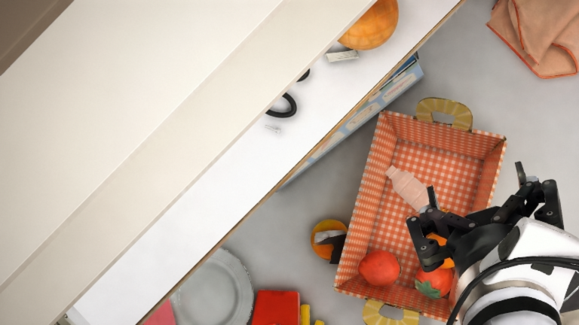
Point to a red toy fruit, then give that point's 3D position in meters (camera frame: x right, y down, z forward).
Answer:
(376,268), at (0.124, 0.151, 2.027)

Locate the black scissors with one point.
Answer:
[290, 99]

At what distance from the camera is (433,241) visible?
1375 millimetres

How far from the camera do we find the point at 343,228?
6.816ft

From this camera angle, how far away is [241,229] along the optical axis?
2.130 metres

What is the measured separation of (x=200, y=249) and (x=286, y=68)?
38.7 cm

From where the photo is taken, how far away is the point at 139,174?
1.301 m

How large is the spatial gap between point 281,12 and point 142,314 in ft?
1.572

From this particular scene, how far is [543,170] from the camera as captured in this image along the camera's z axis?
2.061m

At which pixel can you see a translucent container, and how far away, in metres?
[409, 188], 2.052 metres

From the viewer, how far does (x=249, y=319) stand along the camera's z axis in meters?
2.120

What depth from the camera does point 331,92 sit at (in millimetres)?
1595

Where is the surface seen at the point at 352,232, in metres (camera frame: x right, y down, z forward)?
(0.089, 0.100, 2.010)

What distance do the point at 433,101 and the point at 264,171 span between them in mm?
443

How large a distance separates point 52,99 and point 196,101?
240 mm

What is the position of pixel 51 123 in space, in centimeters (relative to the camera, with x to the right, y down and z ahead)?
(-18.0, -2.9, 107.4)

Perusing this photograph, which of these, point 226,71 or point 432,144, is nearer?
point 226,71

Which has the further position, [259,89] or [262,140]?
[262,140]

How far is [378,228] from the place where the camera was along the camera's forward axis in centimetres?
208.9
